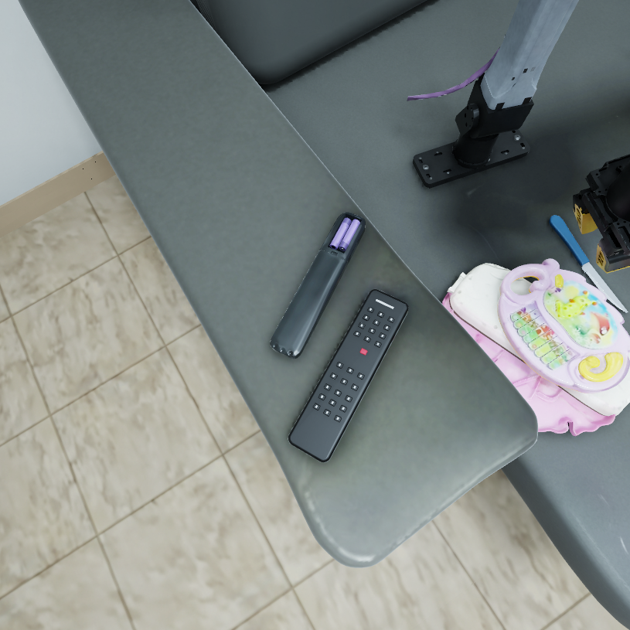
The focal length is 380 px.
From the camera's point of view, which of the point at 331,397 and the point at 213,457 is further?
the point at 213,457

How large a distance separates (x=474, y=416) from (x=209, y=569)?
0.811 m

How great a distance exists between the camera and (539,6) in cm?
44.3

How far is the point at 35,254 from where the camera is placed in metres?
1.238

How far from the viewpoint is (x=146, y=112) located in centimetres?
61.8

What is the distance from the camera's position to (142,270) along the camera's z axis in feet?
3.892

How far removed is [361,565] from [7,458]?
1097 mm

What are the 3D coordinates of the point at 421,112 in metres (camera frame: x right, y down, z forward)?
(0.209, -0.394, 0.777)

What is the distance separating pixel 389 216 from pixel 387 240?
4.8 cm

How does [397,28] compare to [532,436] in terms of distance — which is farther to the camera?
[397,28]

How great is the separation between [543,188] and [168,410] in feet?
3.261

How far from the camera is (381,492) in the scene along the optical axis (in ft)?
1.280

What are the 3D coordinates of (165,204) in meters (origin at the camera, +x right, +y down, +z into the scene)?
(-0.211, -0.153, 0.551)

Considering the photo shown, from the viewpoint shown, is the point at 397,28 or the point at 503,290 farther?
the point at 397,28

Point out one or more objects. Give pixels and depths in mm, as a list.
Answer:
- blue handled knife (558, 222): 654 mm
- lilac toy piano (580, 321): 530 mm
- remote (321, 424): 399 mm

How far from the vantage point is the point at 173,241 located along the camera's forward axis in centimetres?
52.7

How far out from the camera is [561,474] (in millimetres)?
521

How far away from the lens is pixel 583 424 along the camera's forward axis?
0.523m
